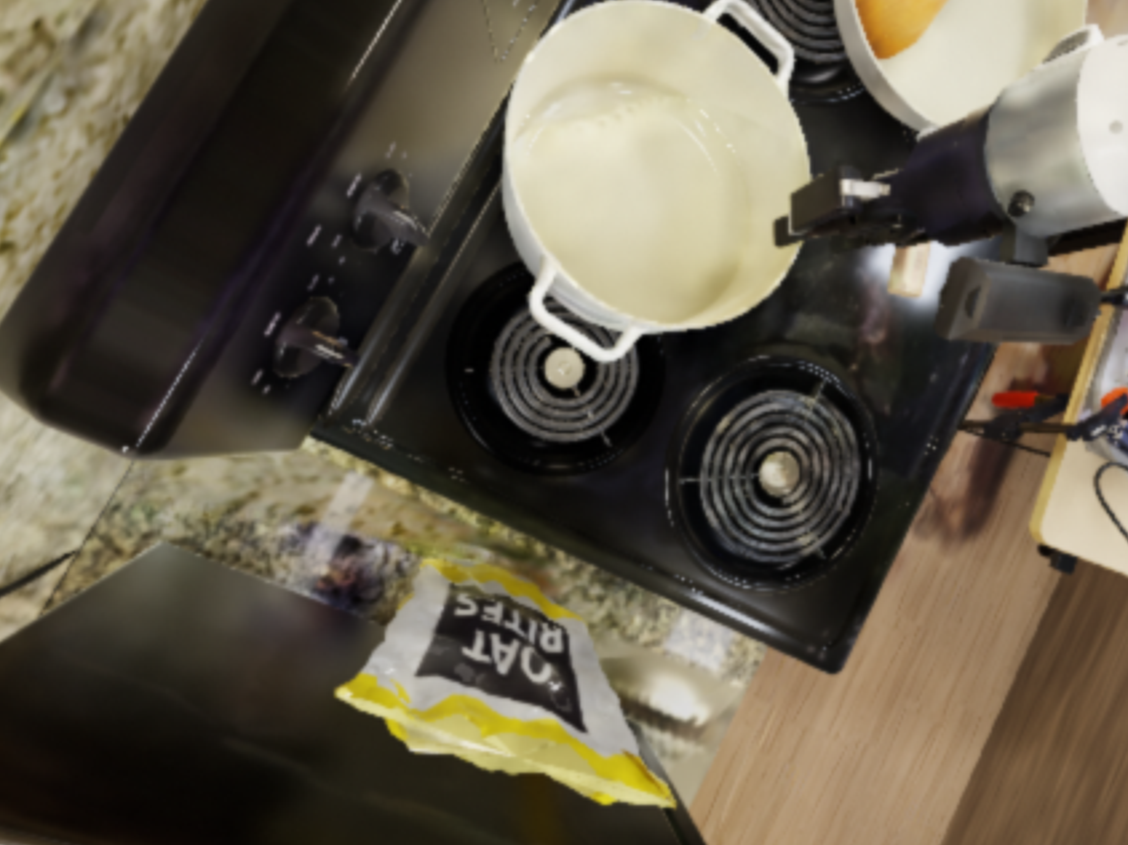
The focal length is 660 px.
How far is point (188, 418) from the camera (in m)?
0.273
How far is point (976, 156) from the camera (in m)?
0.368
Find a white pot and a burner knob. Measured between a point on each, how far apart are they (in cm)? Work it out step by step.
White pot: pixel (632, 220), depth ≈ 57.5 cm
Burner knob: pixel (375, 209), depth ≈ 31.5 cm
Gap in the image plane ≈ 13.0 cm
Depth gap = 57.5 - 31.5 = 26.0 cm
Straight-line distance = √(gap in the image plane² + depth gap²) = √(13.0² + 26.0²) = 29.1 cm
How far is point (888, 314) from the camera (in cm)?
70.0
